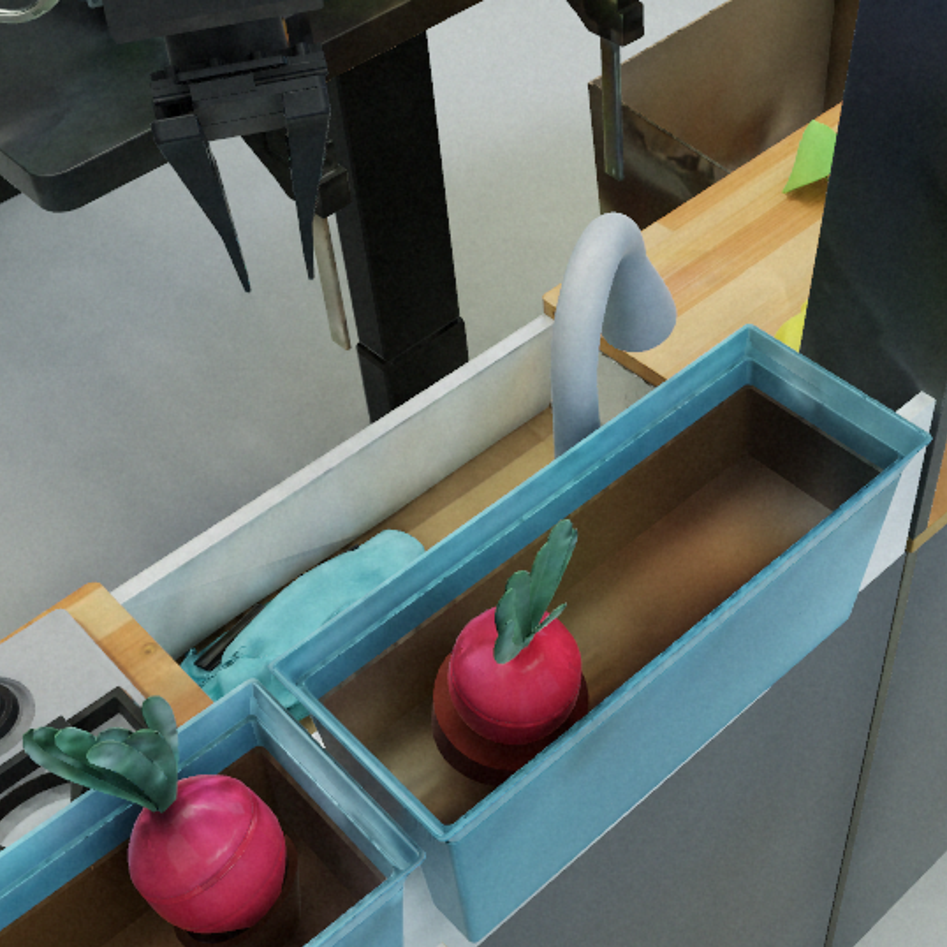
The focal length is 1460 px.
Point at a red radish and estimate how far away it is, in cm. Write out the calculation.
Pixel: (493, 689)
Edges: (459, 634), (568, 631)
Apparent span = √((568 - 459)² + (634 - 631)²) = 109 px
Physical span ≈ 4.0 cm
Depth = focal length · physical span / apparent span = 1460 · 4.0 / 109 = 53.6 cm
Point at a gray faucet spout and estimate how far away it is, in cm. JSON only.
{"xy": [627, 293], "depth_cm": 66.2}
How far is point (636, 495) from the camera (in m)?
0.621
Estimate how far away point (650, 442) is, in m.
0.614
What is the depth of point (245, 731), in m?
0.525
